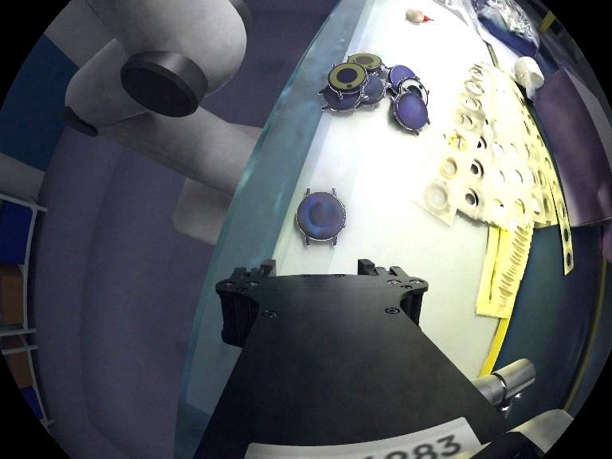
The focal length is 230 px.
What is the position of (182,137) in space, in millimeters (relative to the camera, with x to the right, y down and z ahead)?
(-259, -192, 396)

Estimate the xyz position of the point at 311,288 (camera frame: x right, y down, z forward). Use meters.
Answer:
(0.002, 0.023, 0.086)

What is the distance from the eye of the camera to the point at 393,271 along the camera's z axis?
123 mm

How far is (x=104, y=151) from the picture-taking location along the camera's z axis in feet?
3.79

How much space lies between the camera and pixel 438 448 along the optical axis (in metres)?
0.01

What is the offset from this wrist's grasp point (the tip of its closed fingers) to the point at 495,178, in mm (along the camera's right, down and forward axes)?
(238, -97, 62)

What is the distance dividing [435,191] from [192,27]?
0.972ft

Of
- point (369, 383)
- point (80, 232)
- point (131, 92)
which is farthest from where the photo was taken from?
point (80, 232)

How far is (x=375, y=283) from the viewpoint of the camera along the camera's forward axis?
89mm

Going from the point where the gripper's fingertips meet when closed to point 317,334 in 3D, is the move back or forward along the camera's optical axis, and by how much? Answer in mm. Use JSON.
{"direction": "back", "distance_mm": 105}

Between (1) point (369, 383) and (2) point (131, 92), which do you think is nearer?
(1) point (369, 383)

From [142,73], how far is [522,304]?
52.7cm

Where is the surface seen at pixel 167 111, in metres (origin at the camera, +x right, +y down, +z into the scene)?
(-0.163, -0.138, 0.206)

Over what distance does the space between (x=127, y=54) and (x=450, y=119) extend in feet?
1.27

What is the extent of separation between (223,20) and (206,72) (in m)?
0.06

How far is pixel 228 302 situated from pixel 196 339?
0.19 m

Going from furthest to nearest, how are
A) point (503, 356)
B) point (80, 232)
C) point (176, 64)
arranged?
point (80, 232) > point (503, 356) > point (176, 64)

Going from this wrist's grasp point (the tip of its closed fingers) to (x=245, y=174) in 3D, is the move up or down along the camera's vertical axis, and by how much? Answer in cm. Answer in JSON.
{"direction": "up", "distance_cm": 9.1}

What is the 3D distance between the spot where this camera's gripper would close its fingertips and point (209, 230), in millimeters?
659

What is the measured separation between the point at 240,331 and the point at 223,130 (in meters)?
0.50

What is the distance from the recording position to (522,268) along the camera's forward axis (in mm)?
196

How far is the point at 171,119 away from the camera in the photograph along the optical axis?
0.37 m

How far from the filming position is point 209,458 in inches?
0.60

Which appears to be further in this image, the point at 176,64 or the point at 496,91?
the point at 496,91

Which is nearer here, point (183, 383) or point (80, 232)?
point (183, 383)

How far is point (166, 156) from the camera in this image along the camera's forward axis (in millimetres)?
408

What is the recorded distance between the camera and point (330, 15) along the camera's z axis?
290mm
